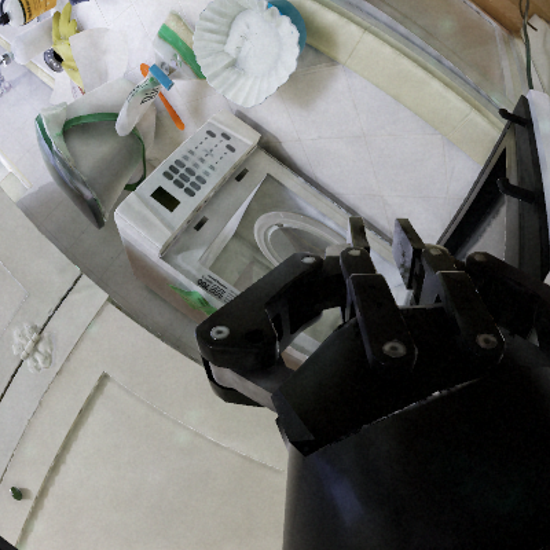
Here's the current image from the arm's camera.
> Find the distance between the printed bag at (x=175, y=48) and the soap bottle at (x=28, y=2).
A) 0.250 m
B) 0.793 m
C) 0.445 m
C
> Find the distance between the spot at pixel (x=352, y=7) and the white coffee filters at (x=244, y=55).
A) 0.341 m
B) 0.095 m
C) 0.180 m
C
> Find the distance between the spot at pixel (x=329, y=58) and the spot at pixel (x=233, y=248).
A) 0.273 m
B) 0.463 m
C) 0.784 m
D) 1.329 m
B
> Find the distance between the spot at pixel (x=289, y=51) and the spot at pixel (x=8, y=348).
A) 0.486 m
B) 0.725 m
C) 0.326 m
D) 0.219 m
A
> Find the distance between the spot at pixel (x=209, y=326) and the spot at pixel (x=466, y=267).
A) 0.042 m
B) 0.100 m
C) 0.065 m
B
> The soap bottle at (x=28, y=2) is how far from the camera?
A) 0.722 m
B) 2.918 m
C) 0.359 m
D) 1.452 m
C
